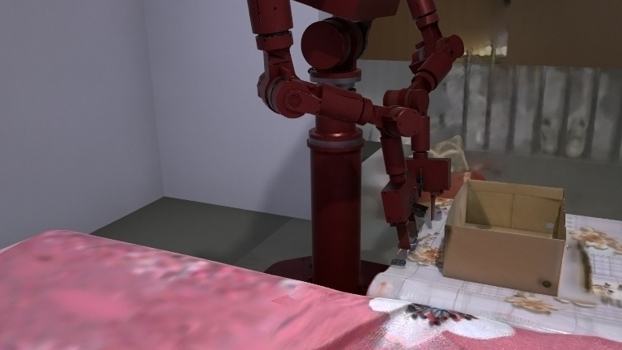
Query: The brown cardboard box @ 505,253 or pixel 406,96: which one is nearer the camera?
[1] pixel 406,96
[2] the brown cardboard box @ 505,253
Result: [2]
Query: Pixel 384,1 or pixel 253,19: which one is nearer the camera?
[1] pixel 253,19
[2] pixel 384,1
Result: [1]
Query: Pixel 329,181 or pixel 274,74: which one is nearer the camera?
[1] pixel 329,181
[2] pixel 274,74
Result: [2]
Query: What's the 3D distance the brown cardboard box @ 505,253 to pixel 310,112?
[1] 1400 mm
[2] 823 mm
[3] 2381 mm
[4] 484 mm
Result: [4]
